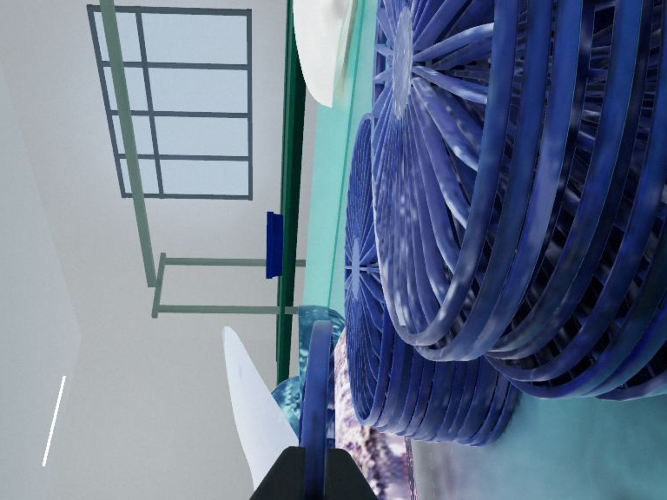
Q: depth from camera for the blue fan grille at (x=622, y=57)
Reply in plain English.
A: The depth is 11.6 cm.
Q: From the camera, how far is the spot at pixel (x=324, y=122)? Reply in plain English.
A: Around 123.8 cm.
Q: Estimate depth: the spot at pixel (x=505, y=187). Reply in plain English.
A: About 13.9 cm from the camera.
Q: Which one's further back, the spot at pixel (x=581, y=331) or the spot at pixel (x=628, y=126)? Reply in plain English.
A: Looks like the spot at pixel (x=581, y=331).
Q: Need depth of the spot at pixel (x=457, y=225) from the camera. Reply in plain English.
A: That's 15.2 cm.
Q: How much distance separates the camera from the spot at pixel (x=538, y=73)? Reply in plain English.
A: Roughly 11.9 cm.
